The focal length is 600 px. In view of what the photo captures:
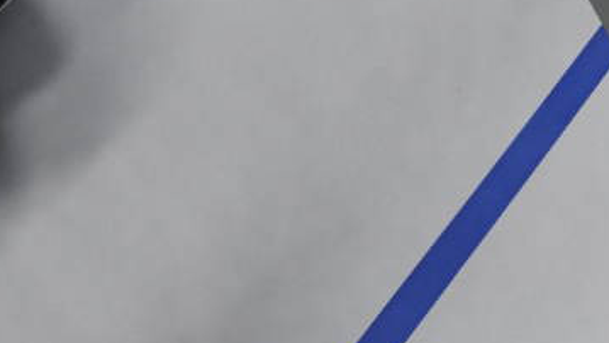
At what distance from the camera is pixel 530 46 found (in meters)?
0.350

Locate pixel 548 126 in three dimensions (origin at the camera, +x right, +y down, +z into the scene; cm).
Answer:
(13.5, -2.4, 36.0)

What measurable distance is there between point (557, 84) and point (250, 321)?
223 millimetres

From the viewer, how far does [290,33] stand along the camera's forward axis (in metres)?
0.274

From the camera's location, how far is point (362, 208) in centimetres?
29.6

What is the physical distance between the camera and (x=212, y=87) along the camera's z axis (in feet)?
0.837

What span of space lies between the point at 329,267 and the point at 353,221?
25 millimetres

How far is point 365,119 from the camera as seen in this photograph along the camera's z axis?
296 millimetres

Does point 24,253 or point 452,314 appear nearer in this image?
point 24,253

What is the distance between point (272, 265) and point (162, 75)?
0.321ft

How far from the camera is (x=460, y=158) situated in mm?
327

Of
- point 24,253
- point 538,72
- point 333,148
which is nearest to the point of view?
point 24,253

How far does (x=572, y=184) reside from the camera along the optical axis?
0.371 m

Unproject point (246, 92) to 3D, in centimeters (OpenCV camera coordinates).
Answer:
(-2.6, -3.4, 26.3)

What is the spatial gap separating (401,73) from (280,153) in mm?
77

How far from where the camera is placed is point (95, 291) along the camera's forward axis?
0.230m

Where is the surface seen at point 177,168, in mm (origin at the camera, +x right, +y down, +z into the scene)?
(-54, -1, 247)

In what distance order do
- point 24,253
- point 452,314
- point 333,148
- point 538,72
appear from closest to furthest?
point 24,253 → point 333,148 → point 452,314 → point 538,72

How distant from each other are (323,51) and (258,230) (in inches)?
3.44

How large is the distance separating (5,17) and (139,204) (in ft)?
0.284

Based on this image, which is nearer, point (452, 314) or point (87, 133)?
point (87, 133)

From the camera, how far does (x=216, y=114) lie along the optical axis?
25.6cm
